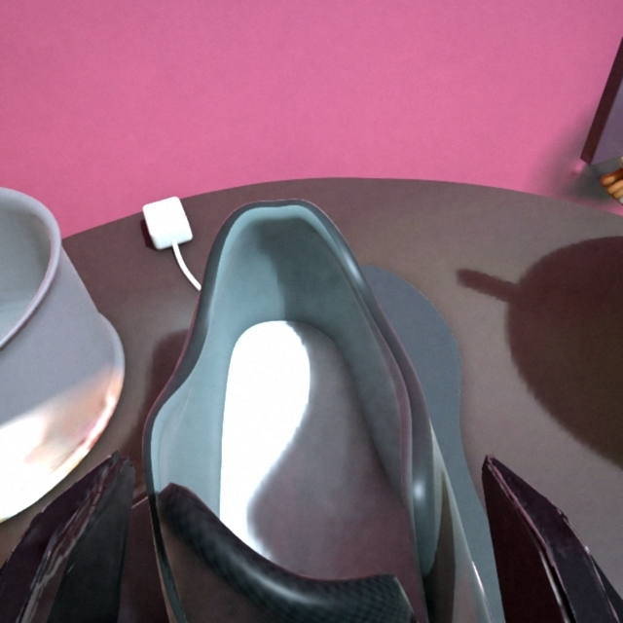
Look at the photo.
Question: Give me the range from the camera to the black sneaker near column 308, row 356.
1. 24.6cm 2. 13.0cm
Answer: 1

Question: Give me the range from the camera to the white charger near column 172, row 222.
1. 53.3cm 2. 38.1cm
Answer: 2

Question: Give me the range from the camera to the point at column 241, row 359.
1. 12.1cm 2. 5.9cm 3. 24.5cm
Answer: 3

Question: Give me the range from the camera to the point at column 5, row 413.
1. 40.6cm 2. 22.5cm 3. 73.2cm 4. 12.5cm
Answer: 2

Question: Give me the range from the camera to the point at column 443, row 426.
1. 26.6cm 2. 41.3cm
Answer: 1

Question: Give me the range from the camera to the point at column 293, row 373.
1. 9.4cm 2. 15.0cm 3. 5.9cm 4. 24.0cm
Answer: 4

